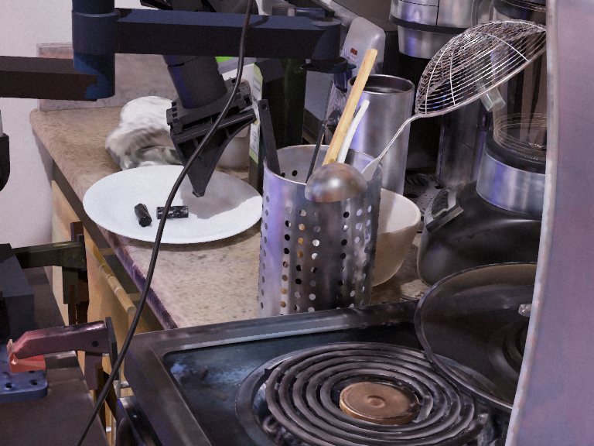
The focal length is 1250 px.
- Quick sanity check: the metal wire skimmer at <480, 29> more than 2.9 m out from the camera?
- nope
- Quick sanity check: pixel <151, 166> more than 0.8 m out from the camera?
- yep
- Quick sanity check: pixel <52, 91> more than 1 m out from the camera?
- nope
